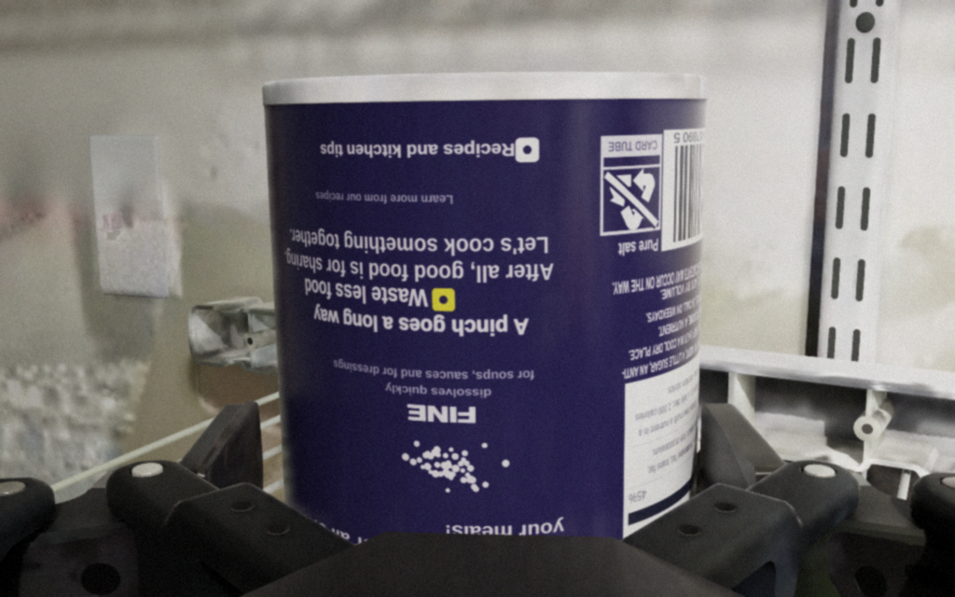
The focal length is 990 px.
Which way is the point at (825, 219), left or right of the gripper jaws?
right

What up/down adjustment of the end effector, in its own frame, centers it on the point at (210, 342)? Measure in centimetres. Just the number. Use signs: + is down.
7.1

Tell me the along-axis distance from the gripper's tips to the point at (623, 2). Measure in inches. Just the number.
11.9

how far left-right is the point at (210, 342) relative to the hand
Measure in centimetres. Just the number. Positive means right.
-15.4

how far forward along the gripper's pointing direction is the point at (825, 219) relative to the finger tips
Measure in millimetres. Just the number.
244

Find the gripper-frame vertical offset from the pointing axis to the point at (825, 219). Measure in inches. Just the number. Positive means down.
-0.5

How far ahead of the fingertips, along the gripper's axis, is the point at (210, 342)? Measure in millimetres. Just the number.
356

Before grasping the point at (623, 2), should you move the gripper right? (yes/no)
Yes.

